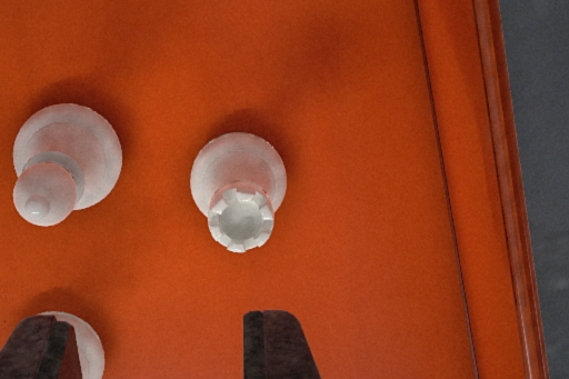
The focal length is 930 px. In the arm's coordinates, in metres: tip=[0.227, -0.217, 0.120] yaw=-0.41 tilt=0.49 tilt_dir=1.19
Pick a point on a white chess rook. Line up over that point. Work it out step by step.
White chess rook: at (238, 197)
Where the gripper would land: (182, 188)
Offset right in the image ≈ 0.010 m
Offset up in the image ≈ 0.007 m
Image right, in the arm's axes = (cos(yaw), sin(yaw)) = (cos(-0.41), sin(-0.41)) = (0.917, -0.399)
Image up, in the arm's axes = (-sin(yaw), cos(yaw)) = (0.399, 0.917)
Move = offset right × image right + offset up × image up = 0.010 × (0.917, -0.399) + 0.007 × (0.399, 0.917) = (0.012, 0.002) m
New position = tip + move = (0.227, -0.217) + (0.012, 0.002) = (0.239, -0.215) m
Length of the move = √(0.012² + 0.002²) = 0.012 m
Already lined up (within 0.02 m)? 0.012 < 0.02, so yes
